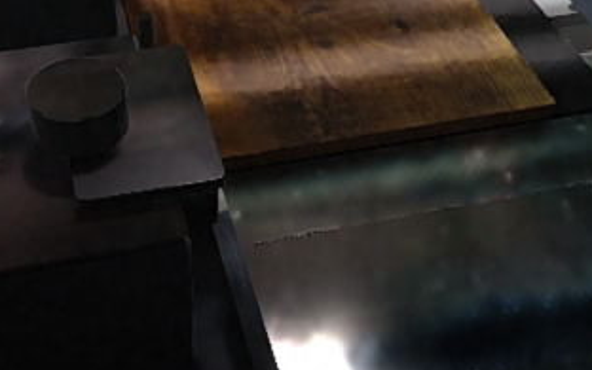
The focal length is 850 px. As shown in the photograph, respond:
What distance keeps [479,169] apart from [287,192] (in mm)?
129

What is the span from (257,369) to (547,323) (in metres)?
0.175

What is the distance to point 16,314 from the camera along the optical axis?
17.82 inches

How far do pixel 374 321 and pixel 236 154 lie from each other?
0.465 feet

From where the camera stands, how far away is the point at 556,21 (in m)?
0.702

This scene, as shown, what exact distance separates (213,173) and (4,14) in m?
0.341

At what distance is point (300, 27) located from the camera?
64.3 cm

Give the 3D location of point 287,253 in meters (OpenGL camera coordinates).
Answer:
(-0.005, -0.041, -0.511)

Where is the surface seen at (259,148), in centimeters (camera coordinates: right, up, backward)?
(-2.4, 2.3, -54.8)

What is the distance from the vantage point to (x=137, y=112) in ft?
1.646

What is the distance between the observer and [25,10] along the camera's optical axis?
2.338 ft

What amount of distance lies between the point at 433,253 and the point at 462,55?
0.178 m

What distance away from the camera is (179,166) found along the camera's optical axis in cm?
47.3

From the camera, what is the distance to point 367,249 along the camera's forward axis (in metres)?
0.516

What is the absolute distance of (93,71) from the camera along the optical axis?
0.483 m

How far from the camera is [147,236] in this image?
1.476 ft

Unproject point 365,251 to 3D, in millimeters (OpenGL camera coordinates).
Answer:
(41, -40, -515)
